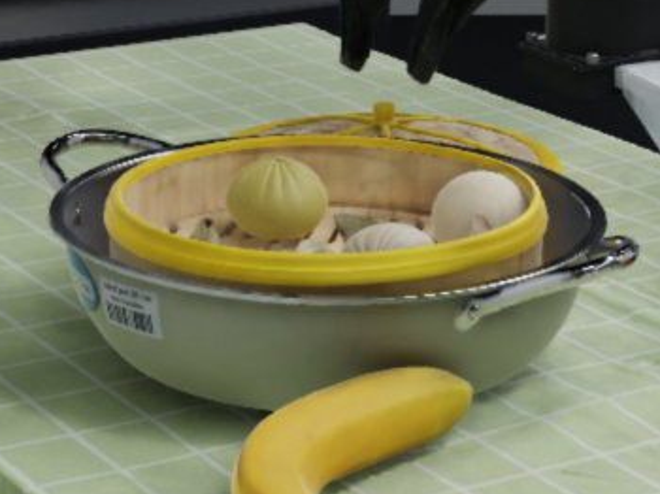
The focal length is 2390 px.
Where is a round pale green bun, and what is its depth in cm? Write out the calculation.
Position in the image: (291, 187)
Opposite edges: (224, 197), (327, 197)
Size in pixels = 327 - 224 = 103 px
Physical size ≈ 5.3 cm
Distance = focal length * physical size / size in pixels = 2390 * 5.3 / 103 = 123.0 cm
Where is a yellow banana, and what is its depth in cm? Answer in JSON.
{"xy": [379, 432], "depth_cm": 105.0}
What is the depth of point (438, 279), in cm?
110.9
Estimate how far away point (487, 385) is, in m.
1.141
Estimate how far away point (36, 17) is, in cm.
225.6
